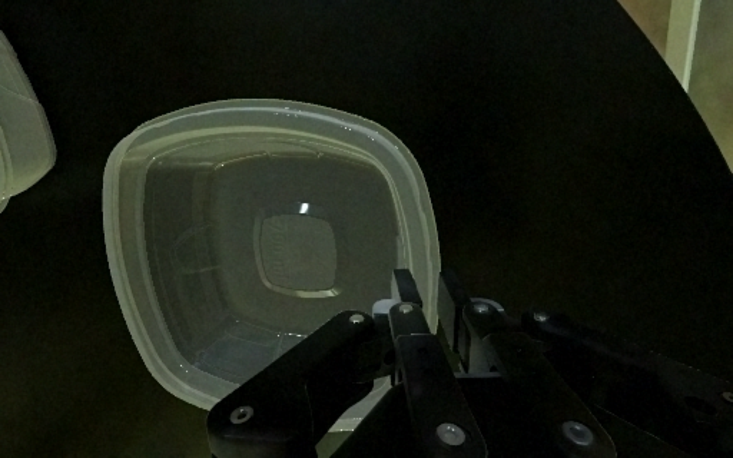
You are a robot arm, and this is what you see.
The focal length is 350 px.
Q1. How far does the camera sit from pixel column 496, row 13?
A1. 17.7 cm

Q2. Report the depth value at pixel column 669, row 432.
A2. 8.4 cm

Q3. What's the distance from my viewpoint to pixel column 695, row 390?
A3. 8.7 cm

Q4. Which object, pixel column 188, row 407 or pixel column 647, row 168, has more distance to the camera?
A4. pixel column 188, row 407

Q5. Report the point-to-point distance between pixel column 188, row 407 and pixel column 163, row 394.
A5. 2.4 cm

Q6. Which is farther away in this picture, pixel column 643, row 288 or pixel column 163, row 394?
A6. pixel column 163, row 394

